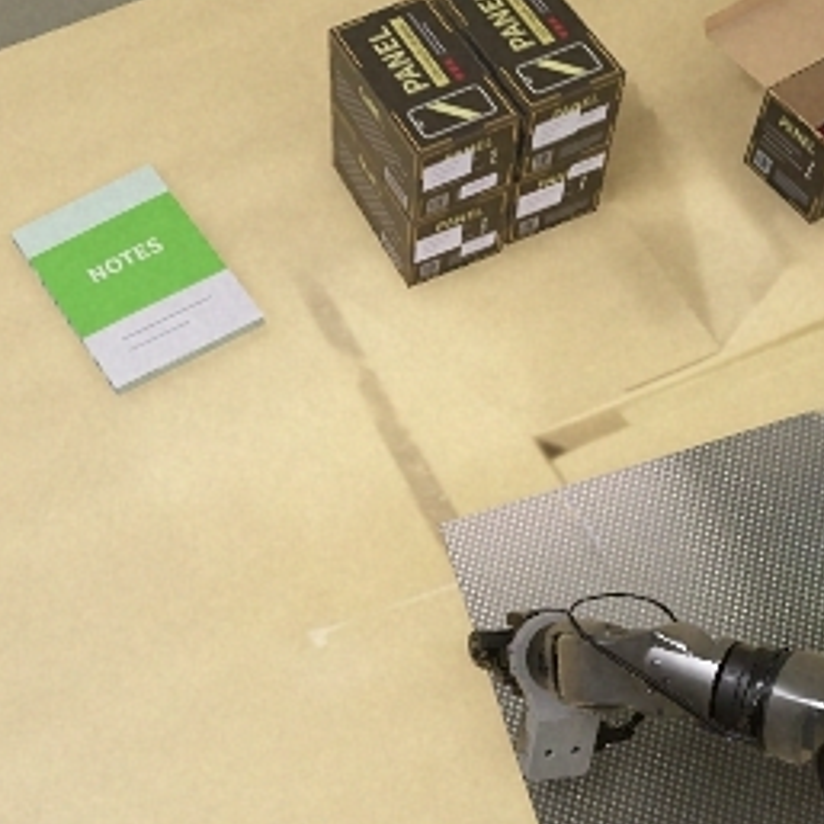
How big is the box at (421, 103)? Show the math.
Physical size ≈ 18.8 cm
Edge pixels: (362, 16), (484, 195)
Apparent size = √((484 − 362)² + (195 − 16)²) = 217 px
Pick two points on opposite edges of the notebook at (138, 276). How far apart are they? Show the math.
Physical size ≈ 15.1 cm
Edge pixels: (69, 323), (201, 235)
Apparent size = √((201 − 69)² + (323 − 235)²) = 159 px
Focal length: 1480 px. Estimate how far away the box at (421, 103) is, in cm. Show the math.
Distance from the camera = focal length × physical size ÷ apparent size = 1480 × 18.8 ÷ 217 = 128.2 cm
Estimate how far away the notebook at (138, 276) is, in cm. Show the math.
Distance from the camera = focal length × physical size ÷ apparent size = 1480 × 15.1 ÷ 159 = 140.6 cm
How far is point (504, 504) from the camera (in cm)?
122.2
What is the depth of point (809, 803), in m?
1.076
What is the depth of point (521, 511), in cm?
121.8
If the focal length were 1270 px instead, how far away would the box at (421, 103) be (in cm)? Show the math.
Distance from the camera = focal length × physical size ÷ apparent size = 1270 × 18.8 ÷ 217 = 110.0 cm
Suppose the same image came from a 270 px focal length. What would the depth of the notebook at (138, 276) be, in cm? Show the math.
Distance from the camera = focal length × physical size ÷ apparent size = 270 × 15.1 ÷ 159 = 25.6 cm
